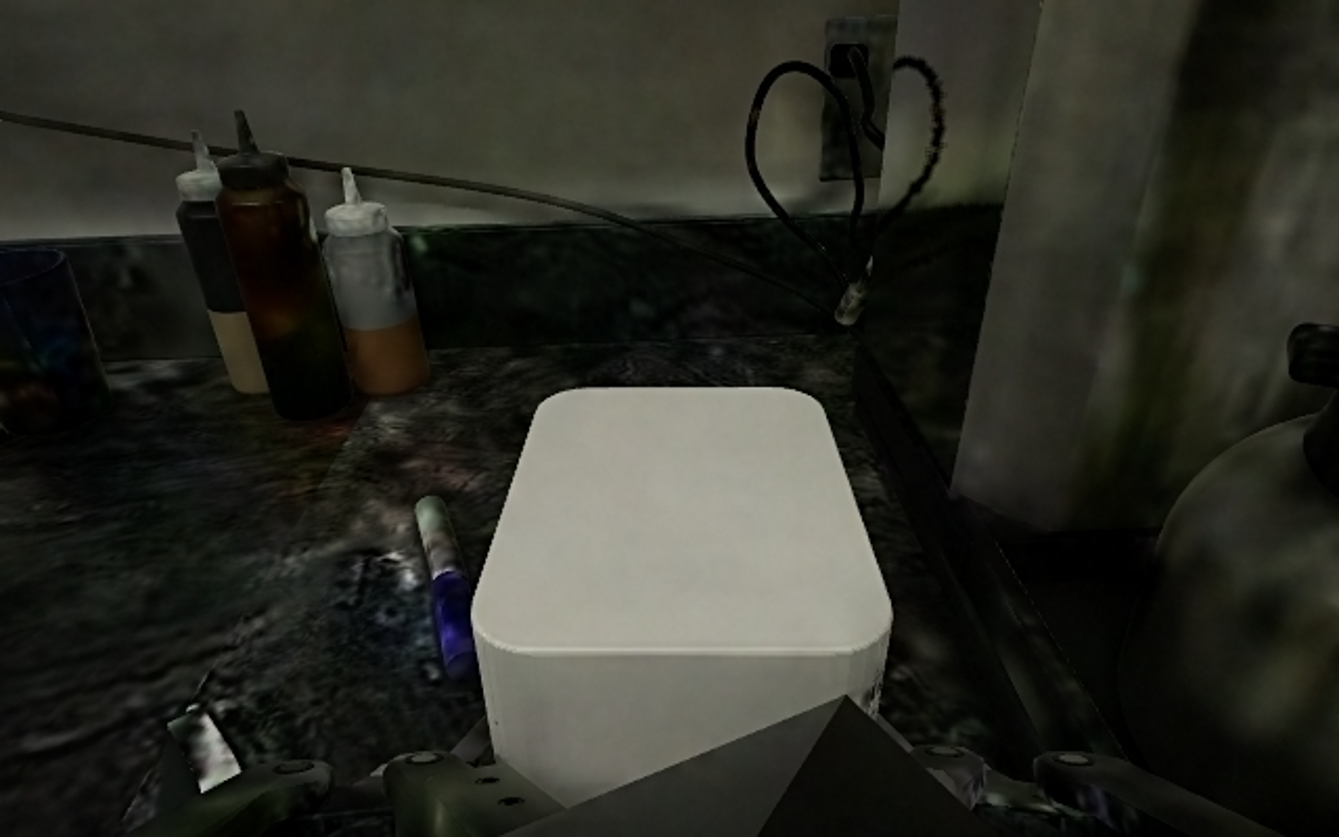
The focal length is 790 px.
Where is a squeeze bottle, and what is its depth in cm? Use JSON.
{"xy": [371, 256], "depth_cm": 54.3}
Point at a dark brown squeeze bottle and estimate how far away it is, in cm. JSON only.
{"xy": [277, 220], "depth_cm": 50.1}
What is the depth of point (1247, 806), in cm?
25.0
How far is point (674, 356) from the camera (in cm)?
65.0
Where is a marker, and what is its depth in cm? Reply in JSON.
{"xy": [450, 555], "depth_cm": 41.0}
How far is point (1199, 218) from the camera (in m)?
0.296
